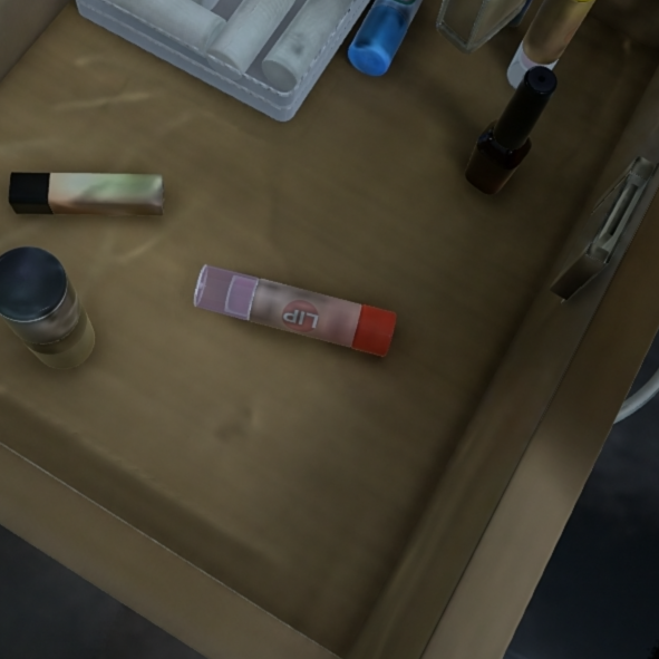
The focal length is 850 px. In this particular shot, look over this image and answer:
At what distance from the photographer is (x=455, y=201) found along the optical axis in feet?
1.126

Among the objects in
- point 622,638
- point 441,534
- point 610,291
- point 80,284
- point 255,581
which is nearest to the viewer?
point 610,291

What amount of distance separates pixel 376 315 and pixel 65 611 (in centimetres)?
56.6

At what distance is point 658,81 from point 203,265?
196mm

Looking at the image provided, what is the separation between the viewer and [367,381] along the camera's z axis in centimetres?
31.7

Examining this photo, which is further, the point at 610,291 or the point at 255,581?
the point at 255,581

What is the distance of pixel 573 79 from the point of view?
366 mm

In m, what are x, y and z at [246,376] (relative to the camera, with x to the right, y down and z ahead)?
(-0.030, 0.017, 0.313)

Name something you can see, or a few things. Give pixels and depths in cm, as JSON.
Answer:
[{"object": "small yellow-capped cylinder", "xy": [551, 30], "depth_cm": 32.1}, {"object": "pink lip product tube", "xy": [346, 321], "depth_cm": 30.6}, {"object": "dark brown nail polish bottle", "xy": [486, 172], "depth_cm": 32.9}, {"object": "beige nail polish bottle", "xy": [461, 20], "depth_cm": 28.4}, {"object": "tan lip colour tube", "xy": [71, 195], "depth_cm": 31.3}]

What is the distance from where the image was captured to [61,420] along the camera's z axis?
11.89 inches

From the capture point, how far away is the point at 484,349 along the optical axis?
325 millimetres

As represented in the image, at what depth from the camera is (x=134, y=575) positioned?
0.219 metres

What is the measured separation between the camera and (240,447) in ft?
1.002

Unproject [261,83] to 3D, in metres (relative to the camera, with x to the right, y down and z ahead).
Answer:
(-0.026, -0.095, 0.327)

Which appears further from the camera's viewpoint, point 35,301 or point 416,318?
point 416,318

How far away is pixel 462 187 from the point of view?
1.132 feet

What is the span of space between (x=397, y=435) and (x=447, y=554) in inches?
3.61

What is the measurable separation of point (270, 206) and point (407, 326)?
7.1 centimetres
